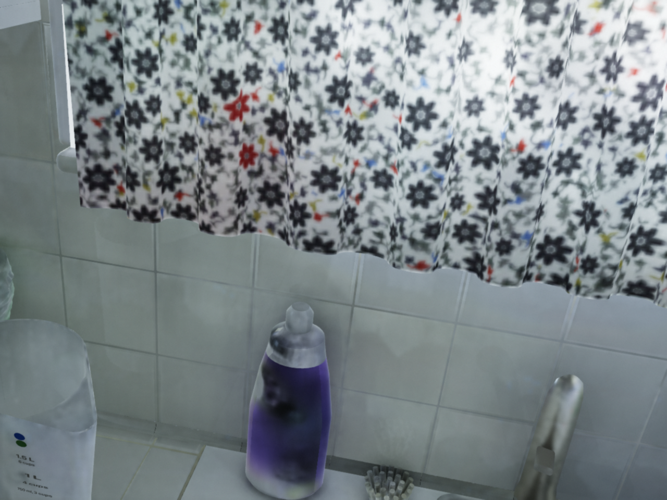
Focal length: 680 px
Estimate the distance between the camera and the soap bottle located at column 303, row 417. I need it in mm.
715 millimeters
camera-to-point column 118, row 367 minus camera-to-point column 622, row 312 (mm)?
134 millimeters
Is the dish brush located at column 379, row 491 less than 1200 millimeters out from the lens?
yes
Depth estimate for point column 24, row 177, please. I need it in mm.
724 millimeters
What's the length of the vector from the soap bottle located at column 303, row 417 to point column 24, row 177 (mm)?
392 millimeters
